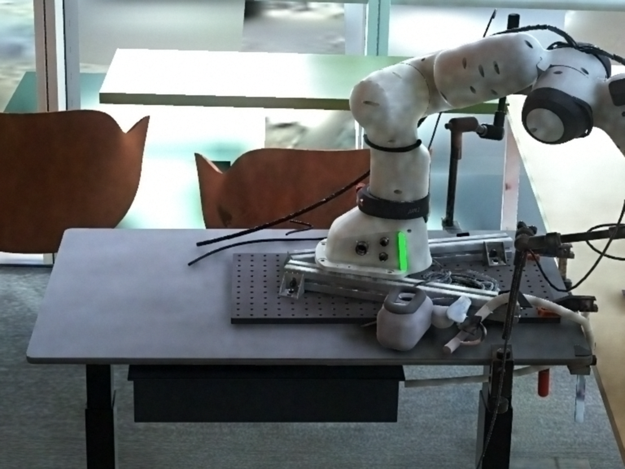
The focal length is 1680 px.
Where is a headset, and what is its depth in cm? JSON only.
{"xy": [413, 309], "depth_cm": 295.6}
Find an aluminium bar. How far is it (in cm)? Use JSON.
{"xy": [438, 246], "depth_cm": 329.5}
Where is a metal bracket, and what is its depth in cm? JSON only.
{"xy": [499, 260], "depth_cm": 332.4}
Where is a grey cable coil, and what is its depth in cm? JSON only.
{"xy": [453, 280], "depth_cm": 322.6}
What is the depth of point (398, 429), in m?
4.45
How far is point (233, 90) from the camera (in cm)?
469.8
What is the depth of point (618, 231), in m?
2.81
